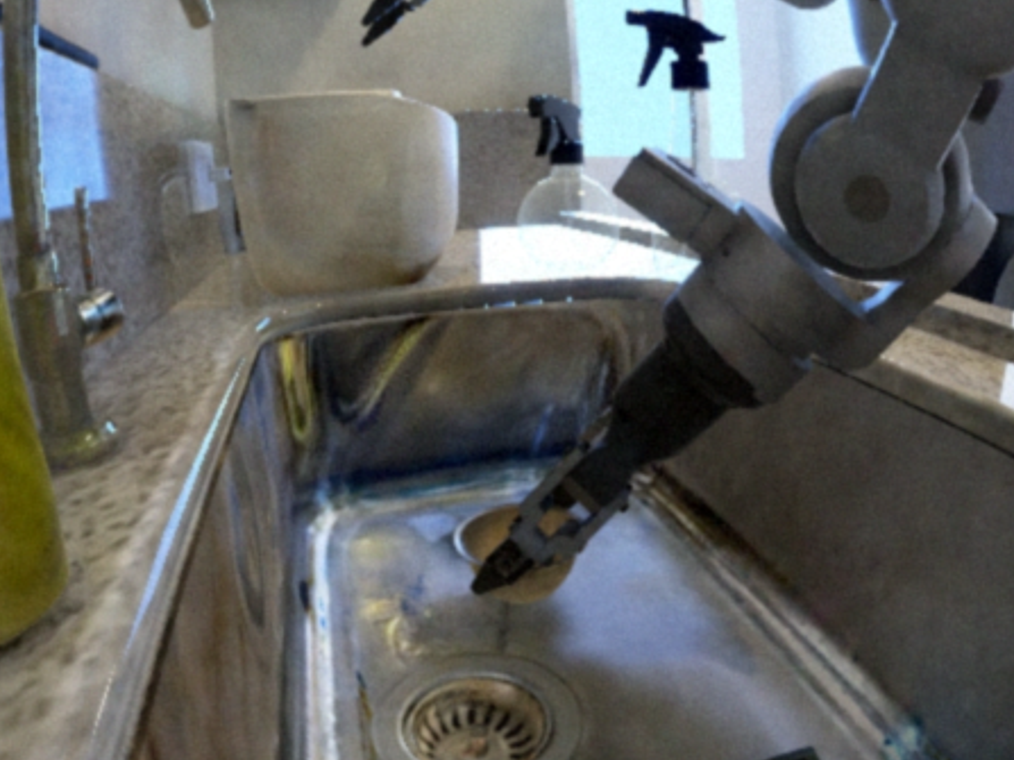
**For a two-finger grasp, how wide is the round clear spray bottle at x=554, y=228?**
around 94 mm

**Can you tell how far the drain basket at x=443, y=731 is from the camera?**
around 357 mm

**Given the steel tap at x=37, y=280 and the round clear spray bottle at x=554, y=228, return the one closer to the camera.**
the steel tap

